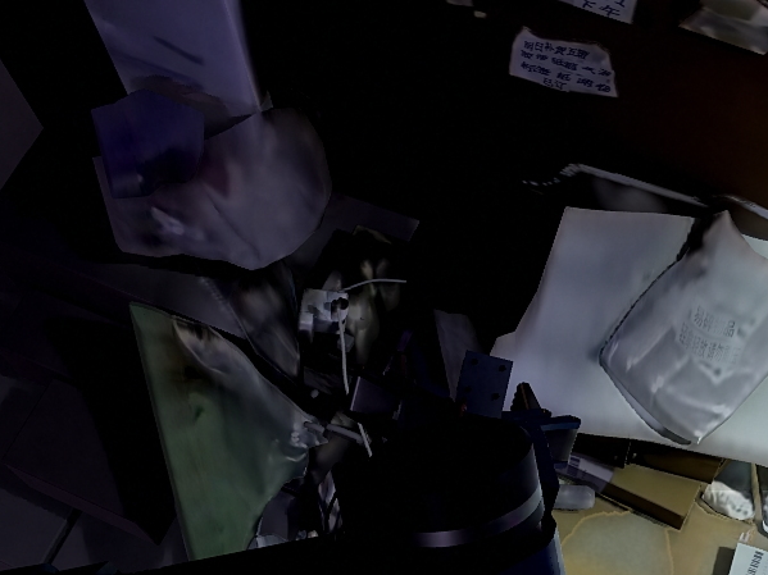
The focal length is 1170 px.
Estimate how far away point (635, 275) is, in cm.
110.3
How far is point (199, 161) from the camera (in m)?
1.252
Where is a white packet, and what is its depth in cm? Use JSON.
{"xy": [698, 340], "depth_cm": 105.0}
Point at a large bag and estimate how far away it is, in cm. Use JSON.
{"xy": [254, 199], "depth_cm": 125.6}
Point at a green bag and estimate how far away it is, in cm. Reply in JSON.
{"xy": [231, 465], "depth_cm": 127.9}
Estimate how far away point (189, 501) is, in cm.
127.2
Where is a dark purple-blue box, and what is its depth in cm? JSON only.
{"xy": [145, 128], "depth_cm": 126.6}
